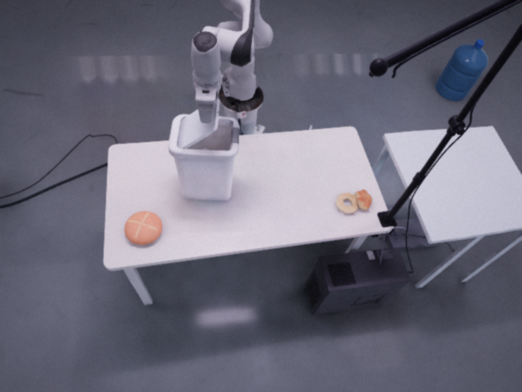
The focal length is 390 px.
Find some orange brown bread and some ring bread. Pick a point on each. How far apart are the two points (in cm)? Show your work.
Orange brown bread: pixel (364, 202), depth ~ 171.2 cm
Ring bread: pixel (351, 208), depth ~ 170.6 cm
Offset in the image plane ~ 6.4 cm
Depth offset = 171.2 - 170.6 = 0.6 cm
Distance = sqrt(offset in the image plane**2 + depth offset**2) = sqrt(6.4**2 + 0.6**2) = 6.4 cm
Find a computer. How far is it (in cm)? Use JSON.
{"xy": [368, 277], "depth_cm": 192.3}
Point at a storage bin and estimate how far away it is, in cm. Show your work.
Location: (203, 166)
Edge pixels: (168, 147), (237, 150)
Apparent size = sqrt((237 - 168)**2 + (150 - 147)**2) = 69 px
Actual size ~ 25.1 cm
Depth = focal length * actual size / apparent size = 390 * 25.1 / 69 = 141.9 cm
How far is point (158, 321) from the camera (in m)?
2.13
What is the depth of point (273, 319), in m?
2.19
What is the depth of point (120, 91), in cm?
301.7
